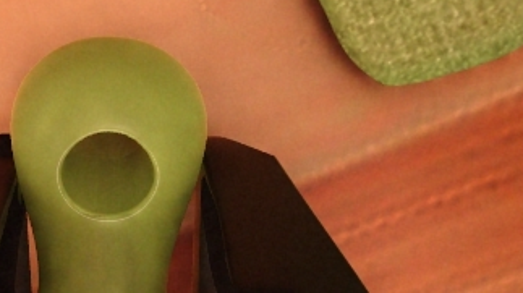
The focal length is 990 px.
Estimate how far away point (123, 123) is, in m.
0.102
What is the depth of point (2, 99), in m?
0.142
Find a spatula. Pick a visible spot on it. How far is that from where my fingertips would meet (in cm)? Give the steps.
Where the fingertips would meet: at (112, 219), depth ≈ 12.2 cm
Spatula: at (104, 214), depth ≈ 10.6 cm
Ahead = object depth − fingertip depth = 10.6 − 12.2 = -1.6 cm
Right of the fingertips ≈ 0.0 cm
Down from the fingertips ≈ -0.4 cm
Total distance = √(ahead² + right² + down²) = √((-1.6)² + 0.0² + (-0.4)²) = 1.6 cm
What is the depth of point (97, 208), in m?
0.106
